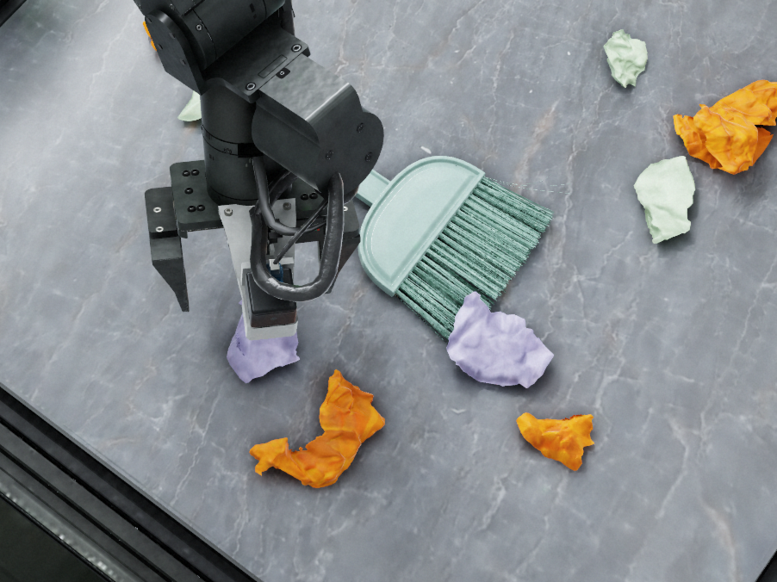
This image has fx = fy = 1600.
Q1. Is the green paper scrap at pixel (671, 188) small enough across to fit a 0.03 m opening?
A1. No.

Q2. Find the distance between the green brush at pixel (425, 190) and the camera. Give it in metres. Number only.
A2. 1.198

